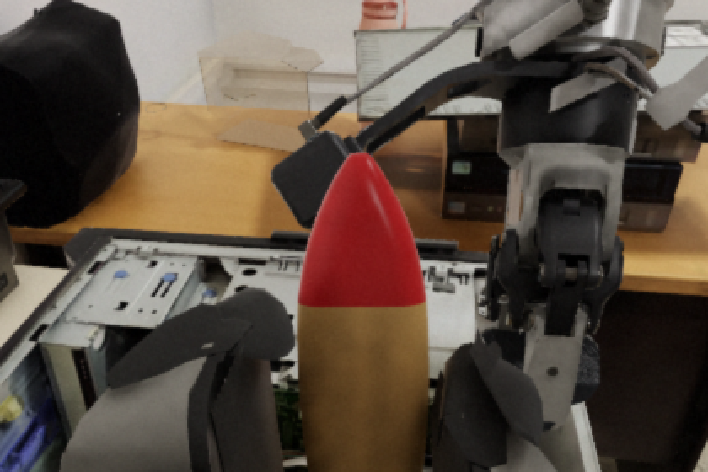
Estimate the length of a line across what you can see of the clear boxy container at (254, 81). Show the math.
Physical size ≈ 21.1 cm
Edge pixels: (242, 144), (264, 33)
Size in pixels = √((264 − 242)² + (144 − 33)²) = 113 px
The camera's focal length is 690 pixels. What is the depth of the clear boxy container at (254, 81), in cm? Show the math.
Distance from the camera = focal length × physical size ÷ size in pixels = 690 × 21.1 ÷ 113 = 128.8 cm
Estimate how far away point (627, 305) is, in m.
1.06
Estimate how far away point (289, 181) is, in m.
0.28
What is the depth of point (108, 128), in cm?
102.7
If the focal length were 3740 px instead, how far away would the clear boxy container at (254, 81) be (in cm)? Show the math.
Distance from the camera = focal length × physical size ÷ size in pixels = 3740 × 21.1 ÷ 113 = 698.4 cm
